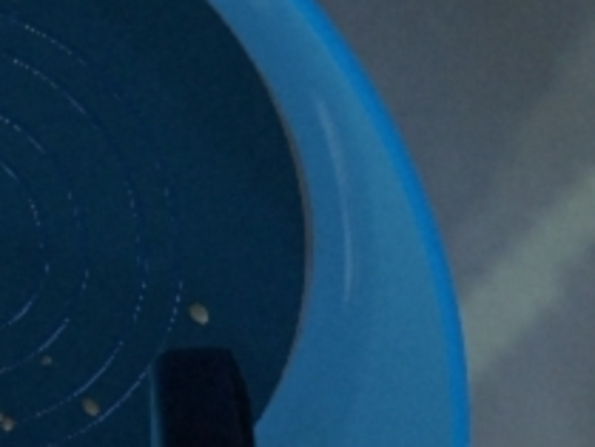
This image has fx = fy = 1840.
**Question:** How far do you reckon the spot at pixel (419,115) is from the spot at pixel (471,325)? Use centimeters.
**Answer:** 2.4 cm

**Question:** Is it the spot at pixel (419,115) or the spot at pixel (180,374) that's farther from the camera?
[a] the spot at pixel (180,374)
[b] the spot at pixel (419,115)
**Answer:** b

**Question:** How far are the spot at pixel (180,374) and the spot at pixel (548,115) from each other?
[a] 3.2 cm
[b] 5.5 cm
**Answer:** b

